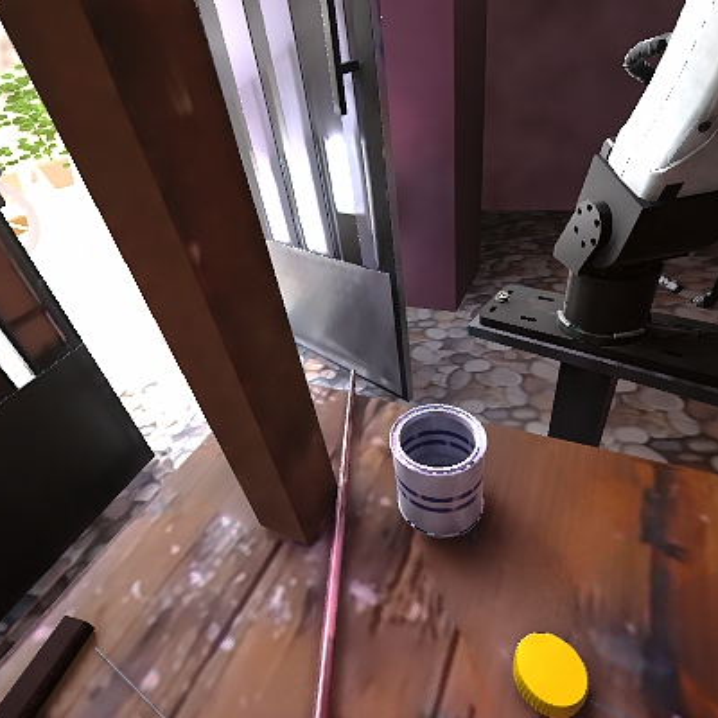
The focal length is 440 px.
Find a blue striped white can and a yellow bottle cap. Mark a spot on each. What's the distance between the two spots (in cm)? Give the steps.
Blue striped white can: pixel (442, 472), depth ≈ 24.1 cm
Yellow bottle cap: pixel (541, 661), depth ≈ 20.5 cm
Difference across the image ≈ 8.7 cm
Depth difference = 24.1 - 20.5 = 3.6 cm
Distance = √(difference across the image² + depth difference²) = √(8.7² + 3.6²) = 9.4 cm
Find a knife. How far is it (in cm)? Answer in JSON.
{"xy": [56, 665], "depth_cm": 24.7}
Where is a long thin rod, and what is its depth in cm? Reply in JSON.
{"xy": [334, 566], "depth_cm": 26.6}
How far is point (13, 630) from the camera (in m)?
1.029
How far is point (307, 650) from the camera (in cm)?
23.9
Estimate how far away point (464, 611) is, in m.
0.240
